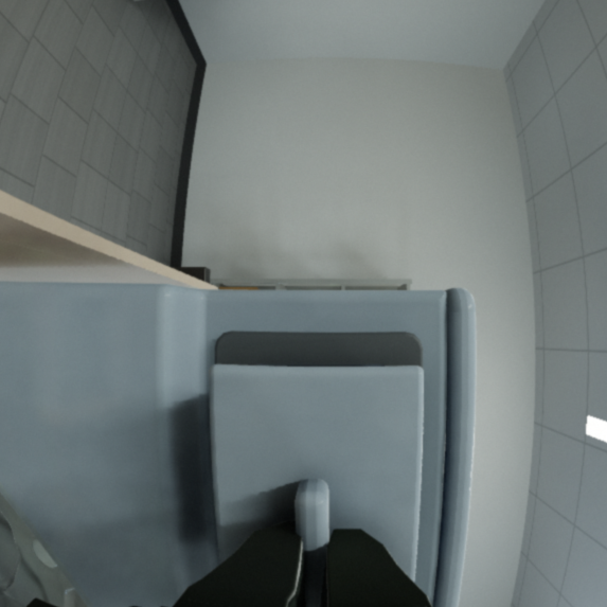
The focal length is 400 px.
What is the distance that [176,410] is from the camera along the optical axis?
12.1 centimetres

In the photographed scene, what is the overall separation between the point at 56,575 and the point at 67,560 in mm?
187

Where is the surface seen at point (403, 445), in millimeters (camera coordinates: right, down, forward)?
(22, 33, 86)

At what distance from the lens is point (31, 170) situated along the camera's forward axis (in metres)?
1.409

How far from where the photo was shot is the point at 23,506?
0.119 meters

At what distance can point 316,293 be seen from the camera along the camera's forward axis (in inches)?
5.30

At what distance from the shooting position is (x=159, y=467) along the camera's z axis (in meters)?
0.116

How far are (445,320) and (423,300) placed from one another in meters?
0.011

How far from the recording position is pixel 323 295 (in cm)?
13.4

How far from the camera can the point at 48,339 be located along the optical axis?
12.2cm

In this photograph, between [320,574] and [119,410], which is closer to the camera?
[320,574]

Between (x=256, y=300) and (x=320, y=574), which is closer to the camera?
(x=320, y=574)

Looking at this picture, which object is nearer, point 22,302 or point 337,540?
point 337,540

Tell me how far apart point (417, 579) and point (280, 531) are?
0.283ft

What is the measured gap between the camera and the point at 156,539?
0.114 metres

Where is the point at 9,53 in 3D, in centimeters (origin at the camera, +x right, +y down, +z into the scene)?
(-121.5, -95.1, 109.3)

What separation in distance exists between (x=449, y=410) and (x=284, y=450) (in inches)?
2.62

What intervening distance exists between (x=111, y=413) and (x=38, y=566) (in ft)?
0.832

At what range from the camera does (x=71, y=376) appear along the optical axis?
0.120 metres

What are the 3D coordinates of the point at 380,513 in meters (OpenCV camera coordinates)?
(0.017, 0.050, 0.085)
